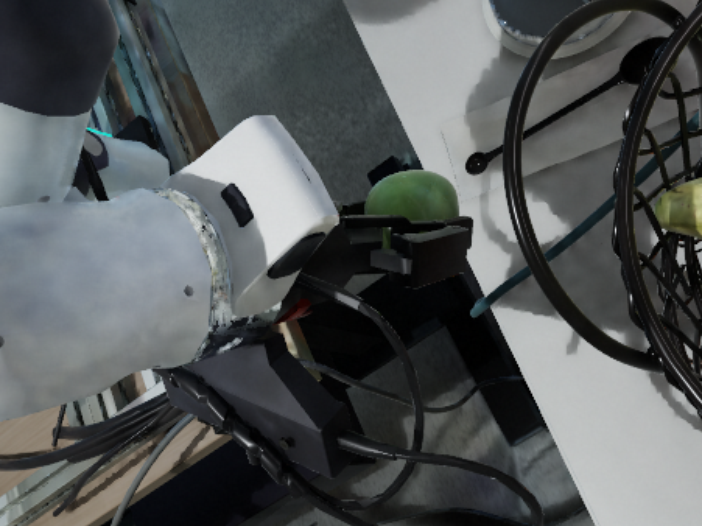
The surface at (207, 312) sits 15.0 inches from the camera.
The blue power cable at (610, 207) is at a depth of 24.4 inches.
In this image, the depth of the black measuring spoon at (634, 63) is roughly 27.4 inches.
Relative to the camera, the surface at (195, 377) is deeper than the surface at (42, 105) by 4.5 inches.
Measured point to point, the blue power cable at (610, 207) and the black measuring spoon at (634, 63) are 6.1 inches apart.
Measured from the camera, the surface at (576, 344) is 27.2 inches away.
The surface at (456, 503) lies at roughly 63.8 inches from the camera.
